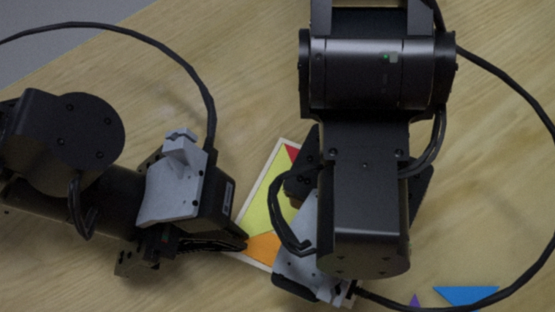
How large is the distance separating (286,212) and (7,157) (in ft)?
0.84

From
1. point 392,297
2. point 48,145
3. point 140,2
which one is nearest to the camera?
point 48,145

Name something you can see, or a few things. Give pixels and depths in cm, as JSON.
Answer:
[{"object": "white tangram board", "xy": [265, 171], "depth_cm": 65.2}]

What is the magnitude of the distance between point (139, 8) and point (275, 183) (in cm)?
137.0

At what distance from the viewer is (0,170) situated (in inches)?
18.50

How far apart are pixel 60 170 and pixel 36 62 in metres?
1.32

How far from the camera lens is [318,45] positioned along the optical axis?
369 millimetres

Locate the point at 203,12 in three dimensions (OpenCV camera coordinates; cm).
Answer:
(-8.1, -15.8, 75.8)

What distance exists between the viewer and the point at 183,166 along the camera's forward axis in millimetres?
514

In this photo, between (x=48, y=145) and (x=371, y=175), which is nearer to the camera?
(x=371, y=175)

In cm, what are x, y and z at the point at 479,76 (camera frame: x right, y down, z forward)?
(20.3, -8.0, 69.5)

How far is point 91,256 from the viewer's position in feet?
2.06

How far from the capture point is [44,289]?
0.62 meters

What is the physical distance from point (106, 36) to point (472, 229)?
0.43 meters

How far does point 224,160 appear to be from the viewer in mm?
668

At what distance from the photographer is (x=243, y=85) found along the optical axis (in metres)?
0.71

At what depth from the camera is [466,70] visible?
2.295 feet

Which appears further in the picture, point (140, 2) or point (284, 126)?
point (140, 2)
